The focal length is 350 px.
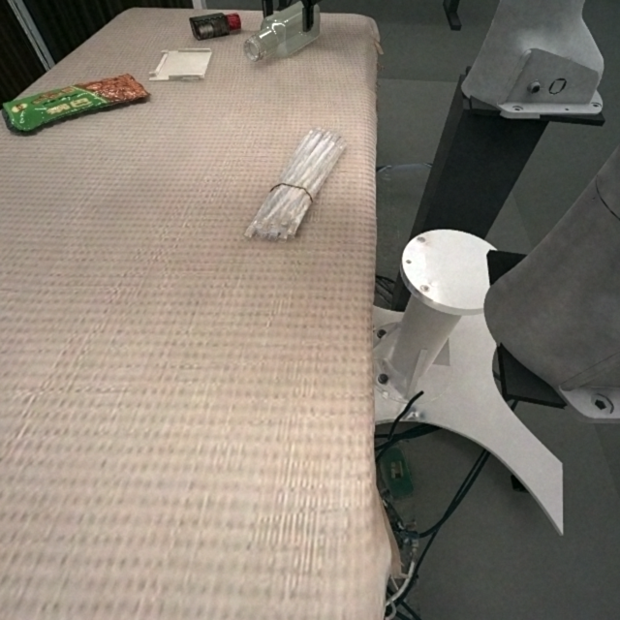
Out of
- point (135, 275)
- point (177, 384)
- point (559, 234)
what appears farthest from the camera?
point (135, 275)

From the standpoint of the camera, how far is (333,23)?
82.2cm

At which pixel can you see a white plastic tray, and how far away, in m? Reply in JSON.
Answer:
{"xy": [186, 69], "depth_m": 0.668}

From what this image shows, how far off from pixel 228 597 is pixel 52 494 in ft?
0.479

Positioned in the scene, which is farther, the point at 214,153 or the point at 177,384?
the point at 214,153

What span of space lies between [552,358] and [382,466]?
0.693 meters

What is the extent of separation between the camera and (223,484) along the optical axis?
254 mm

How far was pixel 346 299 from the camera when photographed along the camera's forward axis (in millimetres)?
352

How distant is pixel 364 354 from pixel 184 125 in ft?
1.563

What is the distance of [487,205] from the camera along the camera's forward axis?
2.367 feet

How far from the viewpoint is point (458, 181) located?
27.25 inches

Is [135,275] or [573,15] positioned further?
[573,15]

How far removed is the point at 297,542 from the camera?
23.4 centimetres

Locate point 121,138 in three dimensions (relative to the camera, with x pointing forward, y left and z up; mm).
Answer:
(530, 287, 262)

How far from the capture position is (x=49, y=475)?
0.258m

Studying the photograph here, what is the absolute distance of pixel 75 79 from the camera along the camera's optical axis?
647mm

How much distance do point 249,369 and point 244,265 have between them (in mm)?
124

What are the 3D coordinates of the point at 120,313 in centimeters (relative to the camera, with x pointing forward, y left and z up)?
(34.2, 18.6, -0.3)
